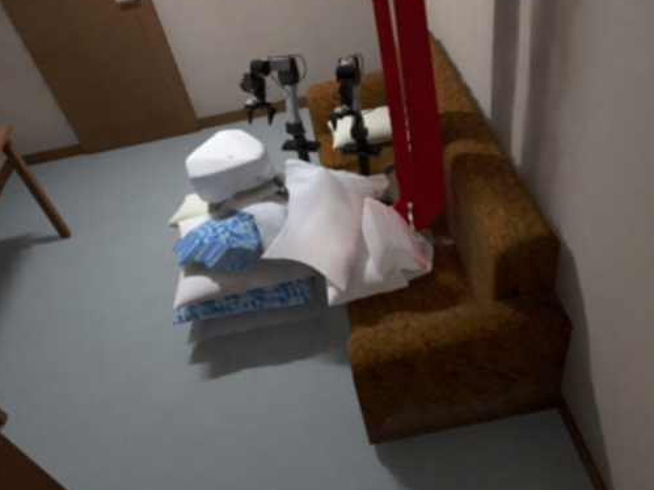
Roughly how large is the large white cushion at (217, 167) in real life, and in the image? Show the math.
Real size ≈ 37.9 cm
Edges: (190, 179), (265, 148)
Apparent size = √((265 - 190)² + (179 - 148)²) = 81 px
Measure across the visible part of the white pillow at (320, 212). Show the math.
Real size ≈ 43.2 cm
Edges: (301, 261), (338, 170)
Apparent size = √((338 - 301)² + (261 - 170)²) = 98 px
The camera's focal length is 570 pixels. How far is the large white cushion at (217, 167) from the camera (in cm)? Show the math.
Distance = focal length × real size / apparent size = 570 × 37.9 / 81 = 266.7 cm
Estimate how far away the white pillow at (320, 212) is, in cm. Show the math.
Distance = focal length × real size / apparent size = 570 × 43.2 / 98 = 251.3 cm
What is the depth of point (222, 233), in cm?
251.4
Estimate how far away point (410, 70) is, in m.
2.050
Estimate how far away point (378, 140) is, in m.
3.207
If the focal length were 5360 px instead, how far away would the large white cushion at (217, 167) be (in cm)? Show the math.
Distance = focal length × real size / apparent size = 5360 × 37.9 / 81 = 2508.0 cm
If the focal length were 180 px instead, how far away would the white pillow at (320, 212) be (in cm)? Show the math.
Distance = focal length × real size / apparent size = 180 × 43.2 / 98 = 79.3 cm
